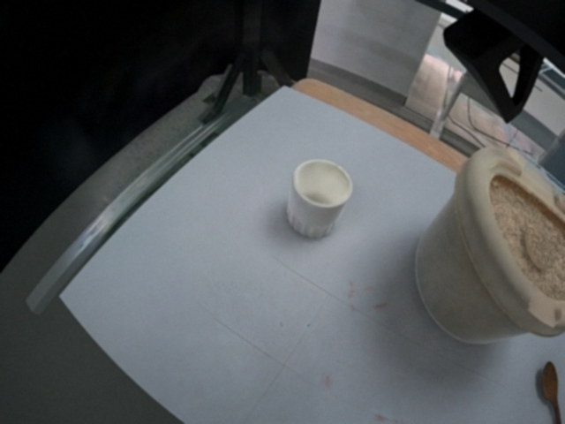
The camera sees the spot at pixel [564, 230] at a depth of 20.3 centimeters.
The range from the camera to the small white ribbed cup located at [321, 208] is 27.2 centimeters.
Along the camera's viewing axis, the brown wooden spoon located at [548, 373] is 22.6 centimeters out.
